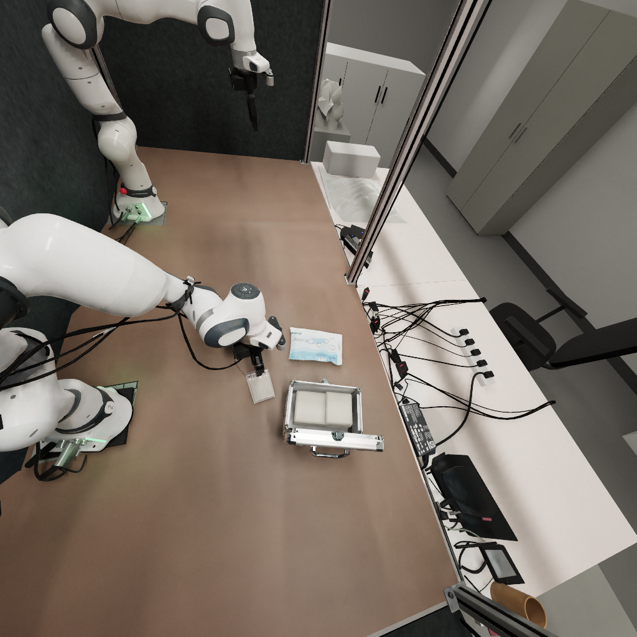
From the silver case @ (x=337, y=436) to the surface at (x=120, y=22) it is 208.3 cm.
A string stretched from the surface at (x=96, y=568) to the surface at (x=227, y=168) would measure 191.6 cm.
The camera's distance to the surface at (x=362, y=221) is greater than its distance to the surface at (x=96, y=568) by 100.9 cm.
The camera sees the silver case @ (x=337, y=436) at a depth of 61.0 cm.
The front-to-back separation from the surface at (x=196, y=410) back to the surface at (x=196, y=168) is 72.9 cm.
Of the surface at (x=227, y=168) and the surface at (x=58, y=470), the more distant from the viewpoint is the surface at (x=227, y=168).
